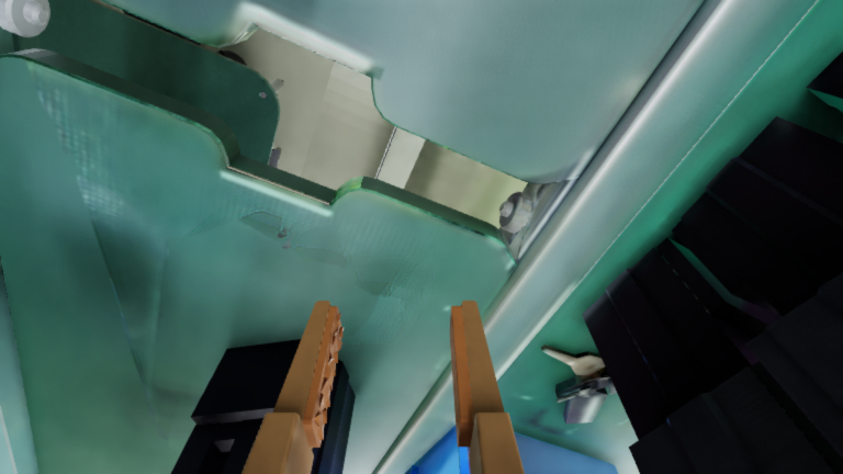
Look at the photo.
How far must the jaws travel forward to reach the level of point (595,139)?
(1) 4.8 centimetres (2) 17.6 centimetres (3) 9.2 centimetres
(2) 17.6 centimetres
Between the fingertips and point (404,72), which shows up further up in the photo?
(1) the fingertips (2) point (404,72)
(2) point (404,72)
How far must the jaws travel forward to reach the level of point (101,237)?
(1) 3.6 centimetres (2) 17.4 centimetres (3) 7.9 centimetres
(2) 17.4 centimetres
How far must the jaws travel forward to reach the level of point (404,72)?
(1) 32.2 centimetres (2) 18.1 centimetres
(2) 18.1 centimetres
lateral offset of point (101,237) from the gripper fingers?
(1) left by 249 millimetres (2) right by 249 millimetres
(1) left by 249 millimetres
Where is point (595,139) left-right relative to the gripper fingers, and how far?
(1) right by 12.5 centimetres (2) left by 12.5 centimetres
(1) right by 12.5 centimetres
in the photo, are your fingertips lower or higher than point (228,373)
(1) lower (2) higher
(2) higher
